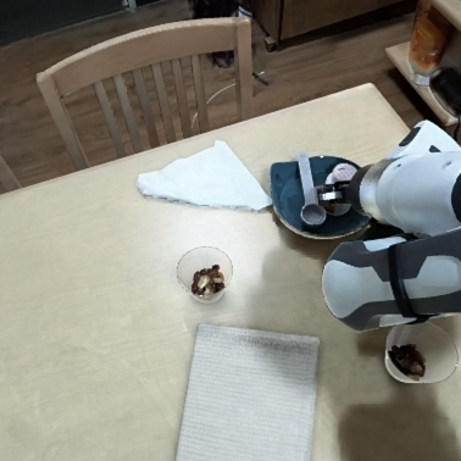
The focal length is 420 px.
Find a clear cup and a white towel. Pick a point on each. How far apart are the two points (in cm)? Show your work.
Clear cup: at (199, 255), depth: about 69.1 cm
White towel: at (240, 401), depth: about 61.3 cm
Gap in the image plane: about 22.2 cm
Depth gap = 69.1 - 61.3 = 7.8 cm
Distance = sqrt(gap in the image plane^2 + depth gap^2) = sqrt(22.2^2 + 7.8^2) = 23.5 cm
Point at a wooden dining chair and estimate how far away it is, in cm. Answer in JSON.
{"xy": [114, 56], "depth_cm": 91.1}
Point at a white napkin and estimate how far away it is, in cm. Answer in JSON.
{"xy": [220, 173], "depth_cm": 82.6}
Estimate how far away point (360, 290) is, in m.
0.417
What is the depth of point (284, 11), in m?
1.991
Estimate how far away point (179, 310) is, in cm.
70.4
